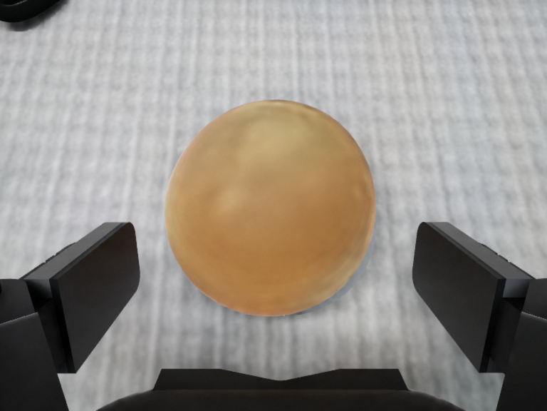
<question>In the approach direction, what's the distance between the fingertips and pixel 258,67, in cm? Format: JSON</question>
<answer>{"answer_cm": 7.0}</answer>
<question>Pixel 33,257 is the target. How far do I shift sideways and vertically to align, in cm? Format: JSON Positive means right and down.</question>
<answer>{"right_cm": -9.4, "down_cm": 1.4}</answer>
<question>Gripper needs to face pixel 258,67. What's the shift across and up/down, in cm? Format: JSON Use signs: + is right and down.</question>
<answer>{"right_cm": -0.8, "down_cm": -6.0}</answer>
<question>How far should you strafe to line up with pixel 326,17, in cm? Format: JSON Use signs: + is right.</question>
<answer>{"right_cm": 2.5}</answer>
